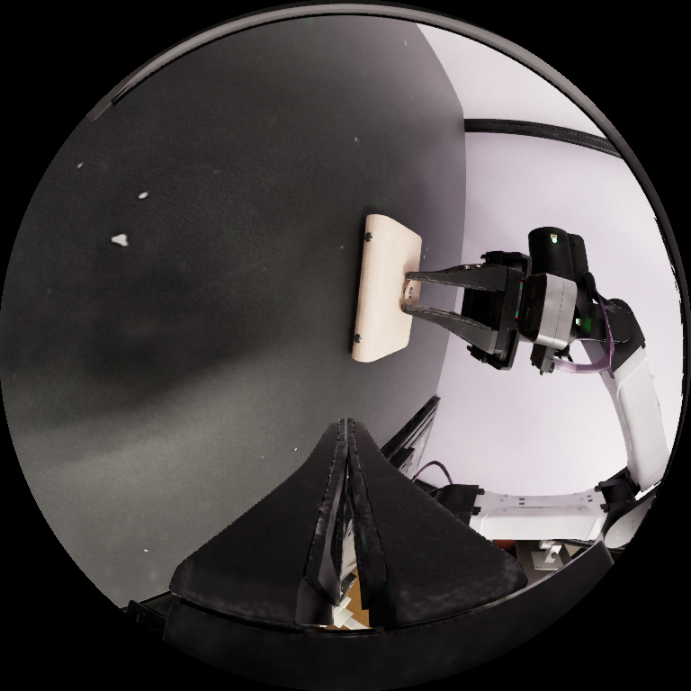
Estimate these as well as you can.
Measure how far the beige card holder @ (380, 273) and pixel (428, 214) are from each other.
16.1 centimetres
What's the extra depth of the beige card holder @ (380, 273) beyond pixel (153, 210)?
9.8 centimetres
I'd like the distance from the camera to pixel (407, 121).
16.3 centimetres
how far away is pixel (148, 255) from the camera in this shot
6.2 centimetres
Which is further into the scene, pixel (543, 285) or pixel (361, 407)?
pixel (361, 407)
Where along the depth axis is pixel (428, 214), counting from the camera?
24.6 centimetres
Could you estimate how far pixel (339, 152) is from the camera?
11.7 centimetres
